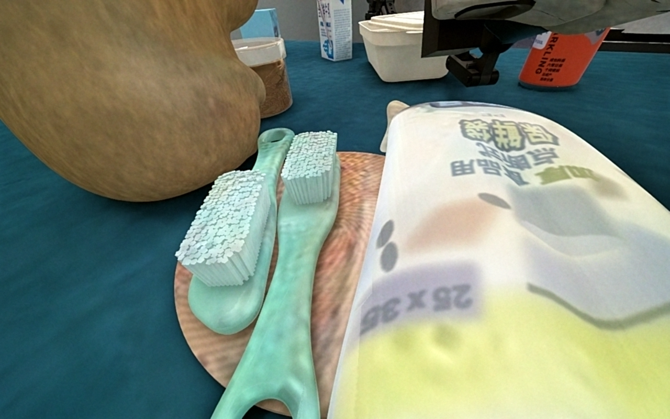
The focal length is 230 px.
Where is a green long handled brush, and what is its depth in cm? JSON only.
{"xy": [284, 344], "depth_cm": 7.3}
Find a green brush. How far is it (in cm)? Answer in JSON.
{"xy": [222, 262], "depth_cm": 7.7}
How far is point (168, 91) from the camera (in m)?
0.113
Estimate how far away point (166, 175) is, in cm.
13.0
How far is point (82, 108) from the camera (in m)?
0.099
